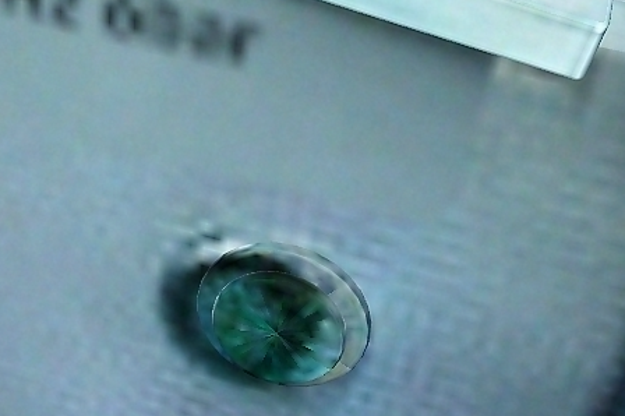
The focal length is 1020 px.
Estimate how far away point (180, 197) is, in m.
0.141
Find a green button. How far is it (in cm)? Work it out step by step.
Position in the image: (260, 312)
Edge pixels: (213, 305), (344, 348)
Apparent size = sqrt((344 - 213)^2 + (348 - 305)^2) = 138 px
Physical size: about 1.9 cm
Distance from the camera = focal length * physical size / apparent size = 1020 * 1.9 / 138 = 14.0 cm
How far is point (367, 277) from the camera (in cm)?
14.0
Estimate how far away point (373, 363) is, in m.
0.147
